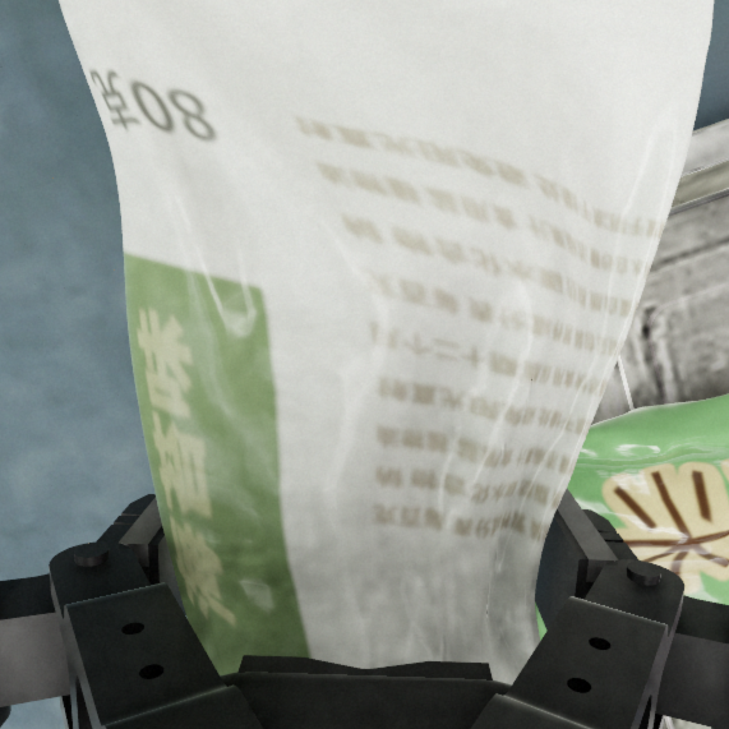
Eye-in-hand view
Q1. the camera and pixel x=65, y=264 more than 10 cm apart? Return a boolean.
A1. true

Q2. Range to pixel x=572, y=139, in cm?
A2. About 11.8 cm from the camera.

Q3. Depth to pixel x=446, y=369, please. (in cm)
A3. It's roughly 10.7 cm from the lens.

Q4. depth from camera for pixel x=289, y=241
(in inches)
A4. Approximately 4.0 in.

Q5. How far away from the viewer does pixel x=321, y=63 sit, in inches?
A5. Its depth is about 4.5 in.

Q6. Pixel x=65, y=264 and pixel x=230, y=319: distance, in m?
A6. Close to 0.152 m.

